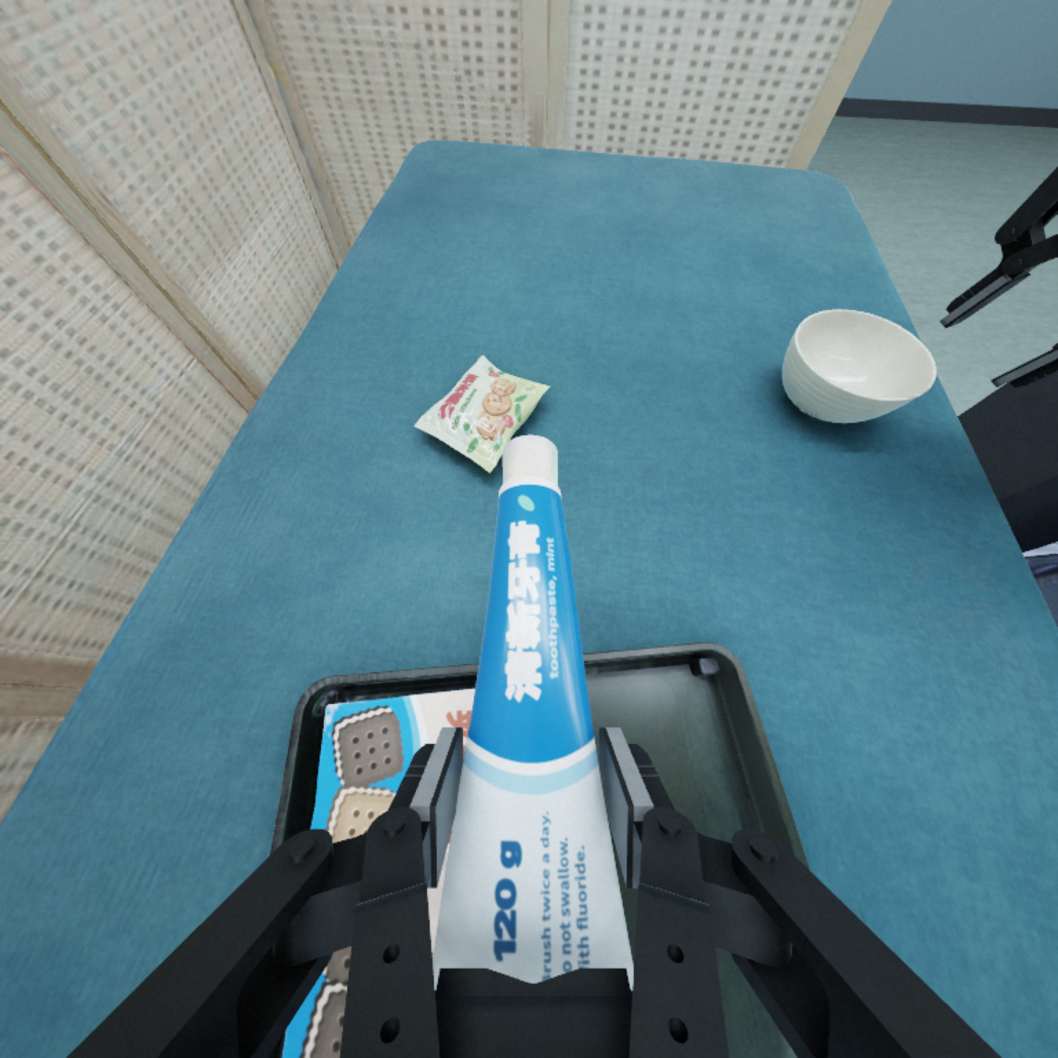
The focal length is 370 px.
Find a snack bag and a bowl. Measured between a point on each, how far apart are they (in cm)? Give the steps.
Snack bag: pixel (488, 402), depth ≈ 33.9 cm
Bowl: pixel (887, 369), depth ≈ 36.4 cm
Difference across the image ≈ 39.2 cm
Depth difference = 36.4 - 33.9 = 2.5 cm
Total distance = sqrt(difference across the image^2 + depth difference^2) = sqrt(39.2^2 + 2.5^2) = 39.3 cm
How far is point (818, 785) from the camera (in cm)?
24.0
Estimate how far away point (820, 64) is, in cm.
59.1
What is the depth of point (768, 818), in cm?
21.9
